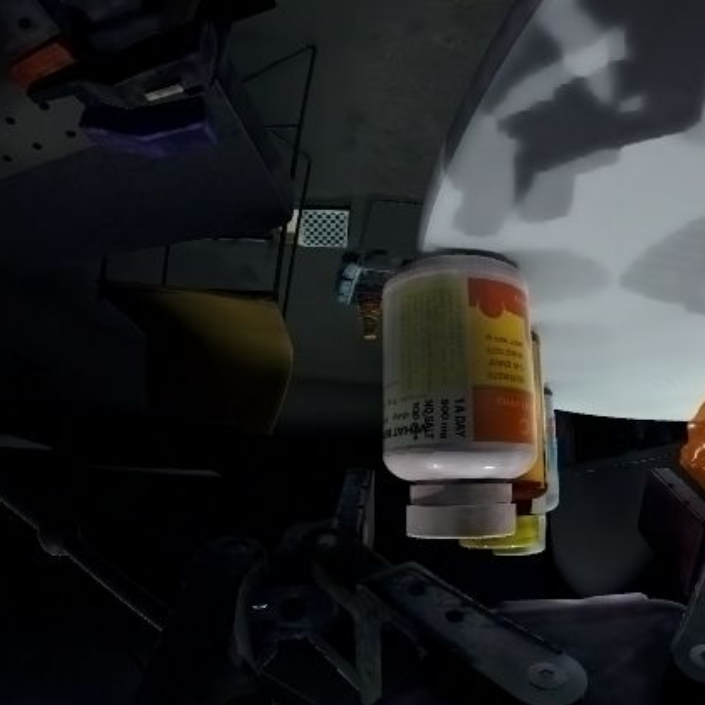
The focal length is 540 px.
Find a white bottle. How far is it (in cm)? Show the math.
Location: (464, 313)
Edge pixels: (459, 255), (459, 485)
Size in the image = 485 - 255 = 230 px
Actual size ~ 7.7 cm
Depth = focal length * actual size / size in the image = 540 * 7.7 / 230 = 18.1 cm
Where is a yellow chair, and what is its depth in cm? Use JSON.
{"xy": [192, 334], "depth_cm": 138.5}
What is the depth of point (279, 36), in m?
1.153
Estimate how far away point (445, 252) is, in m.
0.183
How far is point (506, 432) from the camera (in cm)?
17.2
